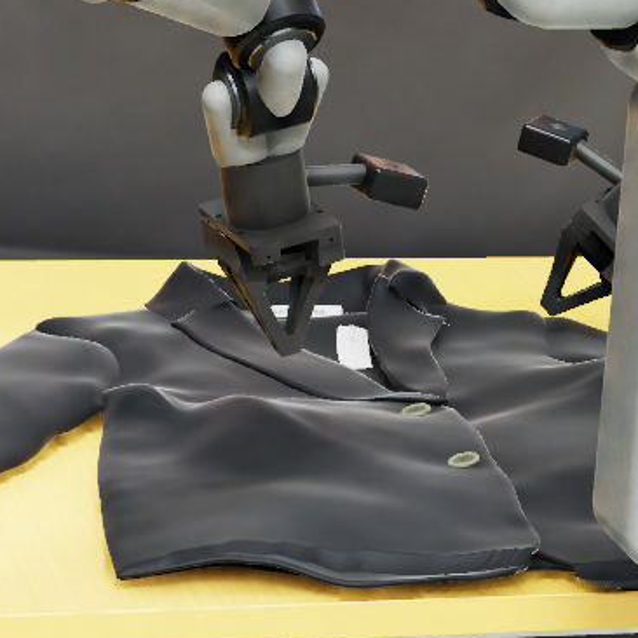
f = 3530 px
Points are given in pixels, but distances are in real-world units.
The distance from the point at (595, 88) to the point at (176, 602) is 1.05 m.
From the lens, the point at (173, 637) is about 2.16 m away.
The camera sees the point at (438, 443) at a depth of 2.41 m.
The depth of the point at (595, 88) is 3.09 m.
Relative to the camera, the point at (82, 309) sits at a depth of 2.78 m.
In terms of distance to the camera, between the point at (405, 192) and the point at (407, 278) the larger belongs to the point at (407, 278).
